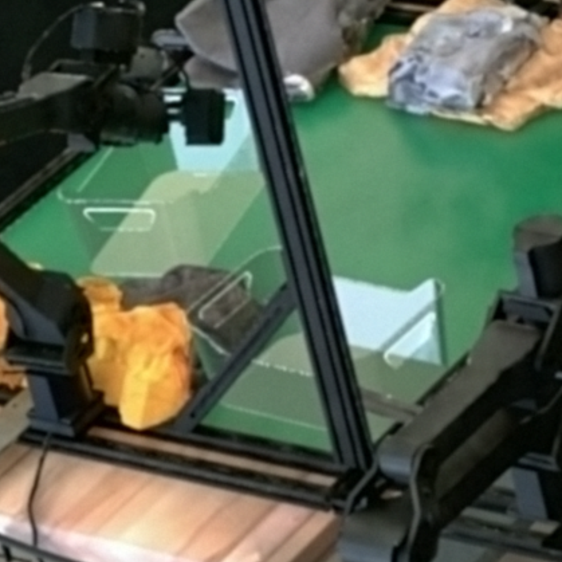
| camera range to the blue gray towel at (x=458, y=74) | 4.71 metres. |
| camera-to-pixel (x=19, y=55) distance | 6.28 metres. |
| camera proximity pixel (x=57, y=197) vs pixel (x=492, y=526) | Pixel (x=492, y=526). |
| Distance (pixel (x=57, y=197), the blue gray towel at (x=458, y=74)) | 0.50 metres. |
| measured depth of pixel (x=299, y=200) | 3.98 metres. |
